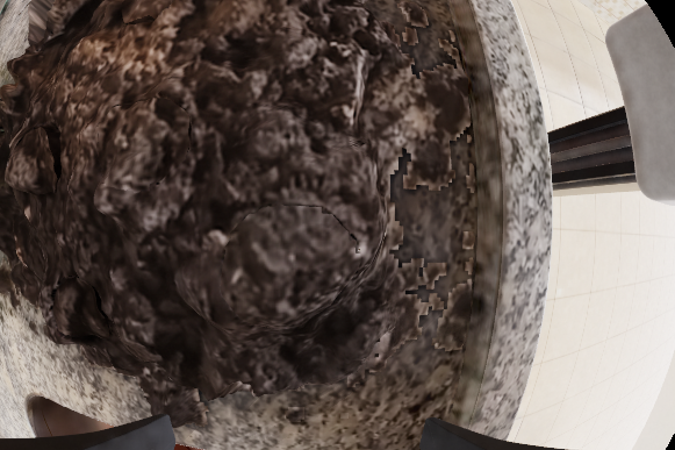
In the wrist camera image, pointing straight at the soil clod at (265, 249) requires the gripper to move up.
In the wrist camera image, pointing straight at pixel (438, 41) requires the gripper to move up.
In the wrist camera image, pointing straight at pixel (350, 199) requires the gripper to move up.
